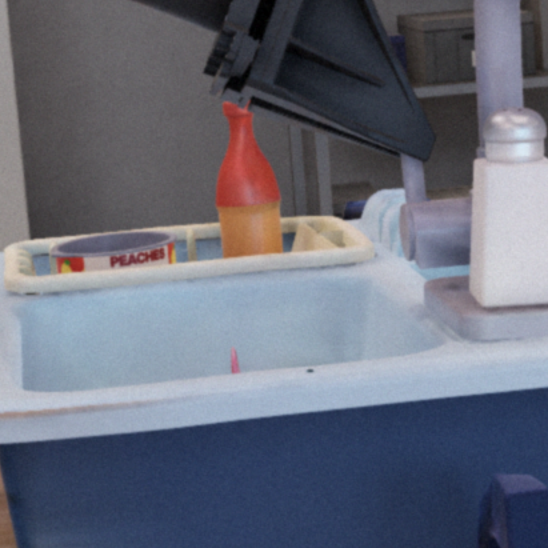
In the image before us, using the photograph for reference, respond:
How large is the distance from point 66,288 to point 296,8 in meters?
0.22

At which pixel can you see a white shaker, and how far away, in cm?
(524, 195), 81.7 cm

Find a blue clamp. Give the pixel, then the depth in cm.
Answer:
(519, 515), 74.3 cm

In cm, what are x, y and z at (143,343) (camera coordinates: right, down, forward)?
(-6.4, 3.4, 99.4)

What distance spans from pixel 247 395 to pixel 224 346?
0.752 feet

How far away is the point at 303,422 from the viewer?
0.79 metres

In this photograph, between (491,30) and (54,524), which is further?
(491,30)

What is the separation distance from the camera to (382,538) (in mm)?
809

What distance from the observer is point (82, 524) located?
2.597 ft

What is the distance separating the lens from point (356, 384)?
77.5 centimetres

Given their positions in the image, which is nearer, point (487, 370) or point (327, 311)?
point (487, 370)

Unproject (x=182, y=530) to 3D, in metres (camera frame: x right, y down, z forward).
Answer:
(-0.036, 0.100, 0.797)

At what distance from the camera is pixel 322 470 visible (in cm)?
79.9

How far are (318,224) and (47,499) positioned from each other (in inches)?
14.85

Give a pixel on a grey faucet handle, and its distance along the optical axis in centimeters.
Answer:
(419, 188), 87.0 centimeters

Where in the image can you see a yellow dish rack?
(343, 239)

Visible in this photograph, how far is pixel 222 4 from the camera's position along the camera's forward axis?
0.85m

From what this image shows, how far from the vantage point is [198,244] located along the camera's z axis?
1129 mm

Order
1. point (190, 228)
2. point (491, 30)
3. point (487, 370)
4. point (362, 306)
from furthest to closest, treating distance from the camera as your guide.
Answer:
point (190, 228) → point (362, 306) → point (491, 30) → point (487, 370)

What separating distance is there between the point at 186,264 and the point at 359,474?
0.764ft

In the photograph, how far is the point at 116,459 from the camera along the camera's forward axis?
0.79 metres
